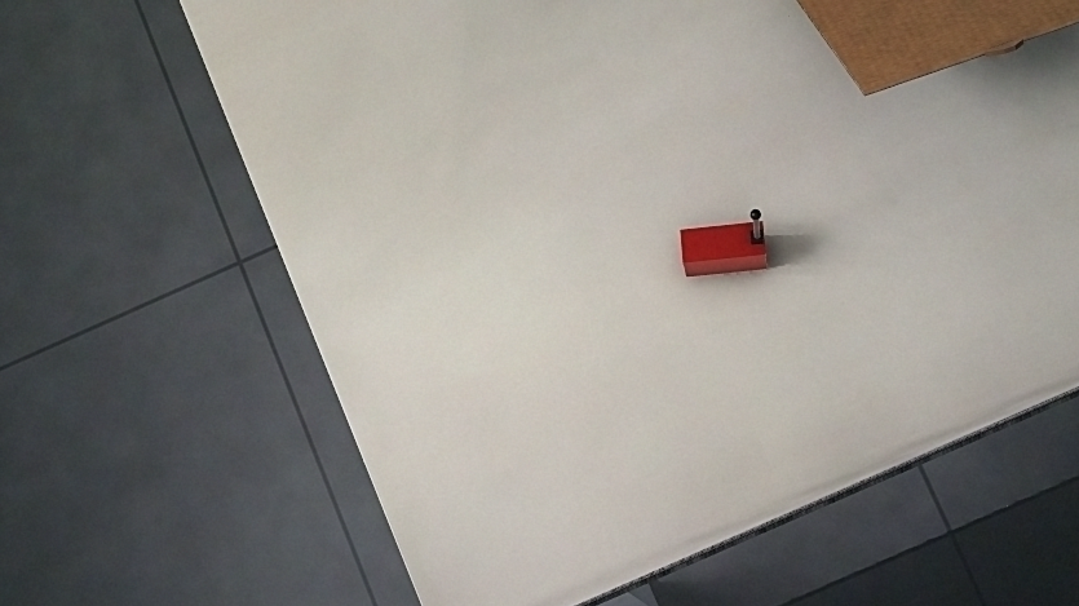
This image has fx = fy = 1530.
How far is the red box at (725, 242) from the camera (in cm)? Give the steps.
True size ≈ 4.9 cm
Opposite edges: (681, 247), (764, 238)
Size in pixels = √((764 − 681)² + (247 − 238)²) = 83 px
Distance from the camera = focal length × true size ÷ size in pixels = 1530 × 4.9 ÷ 83 = 90.3 cm
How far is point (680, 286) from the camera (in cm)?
91.0
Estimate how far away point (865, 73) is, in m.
0.834
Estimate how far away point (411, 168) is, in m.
0.934
